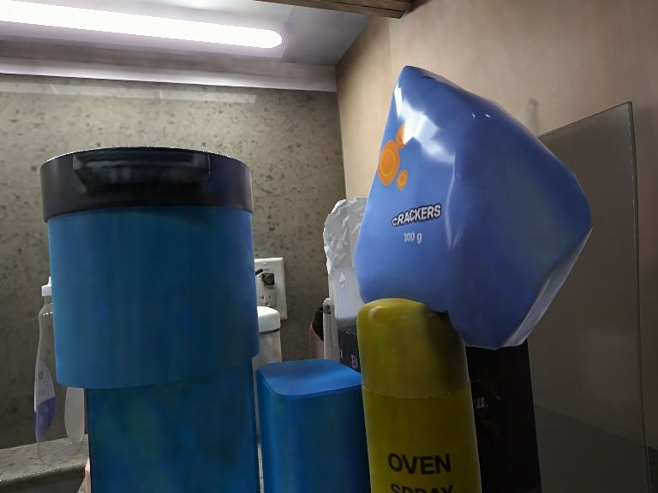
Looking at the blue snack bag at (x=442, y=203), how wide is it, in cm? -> Around 13.7 cm across.
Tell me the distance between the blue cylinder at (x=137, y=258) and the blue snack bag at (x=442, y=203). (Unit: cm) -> About 16.0 cm apart.
